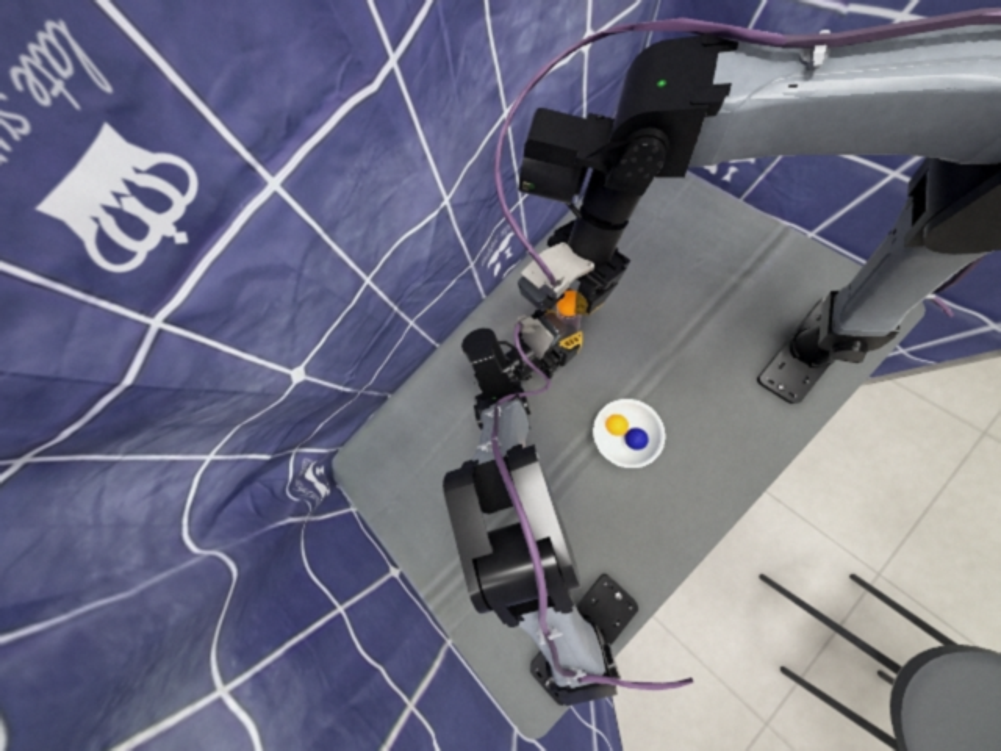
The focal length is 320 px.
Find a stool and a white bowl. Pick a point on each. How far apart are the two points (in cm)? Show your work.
Stool: pixel (948, 678), depth ≈ 62.5 cm
White bowl: pixel (613, 451), depth ≈ 56.1 cm
Gap across the image ≈ 82.7 cm
Depth gap = 62.5 - 56.1 = 6.4 cm
Straight-line distance = √(gap across the image² + depth gap²) = √(82.7² + 6.4²) = 82.9 cm
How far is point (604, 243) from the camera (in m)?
0.36
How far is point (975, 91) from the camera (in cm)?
17.9
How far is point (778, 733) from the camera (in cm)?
99.3
